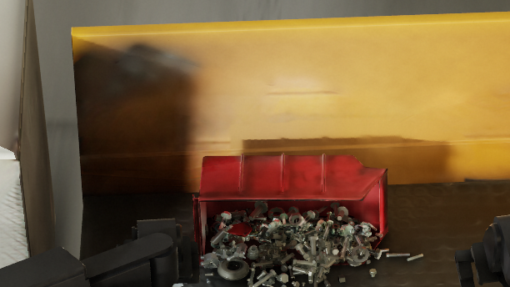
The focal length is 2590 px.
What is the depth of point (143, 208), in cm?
423.1
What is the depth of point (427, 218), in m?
4.209
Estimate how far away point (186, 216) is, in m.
4.213
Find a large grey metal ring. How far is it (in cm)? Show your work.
Location: (239, 263)
Edges: (217, 269), (249, 269)
Apparent size = 249 - 217 = 32 px
Physical size: about 5.0 cm
Distance from the camera = focal length * physical size / apparent size = 2590 * 5.0 / 32 = 404.7 cm
